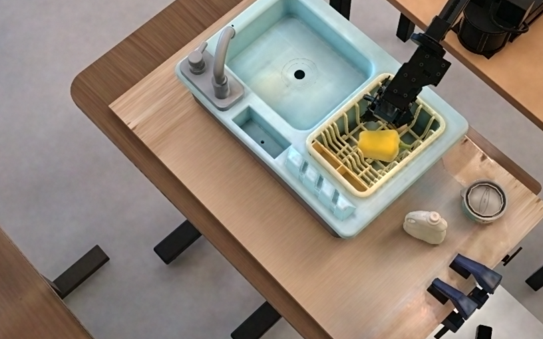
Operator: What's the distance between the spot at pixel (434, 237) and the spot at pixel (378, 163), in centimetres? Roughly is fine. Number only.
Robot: 14
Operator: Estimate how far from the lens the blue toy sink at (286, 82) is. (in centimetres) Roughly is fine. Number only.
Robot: 116
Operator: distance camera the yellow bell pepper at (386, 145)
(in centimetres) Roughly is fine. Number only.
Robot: 105
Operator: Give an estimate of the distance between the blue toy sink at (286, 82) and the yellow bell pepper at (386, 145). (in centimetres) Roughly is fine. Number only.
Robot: 21
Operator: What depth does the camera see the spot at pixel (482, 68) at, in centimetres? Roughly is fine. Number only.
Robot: 120
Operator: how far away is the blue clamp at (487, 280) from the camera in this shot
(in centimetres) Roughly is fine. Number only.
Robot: 100
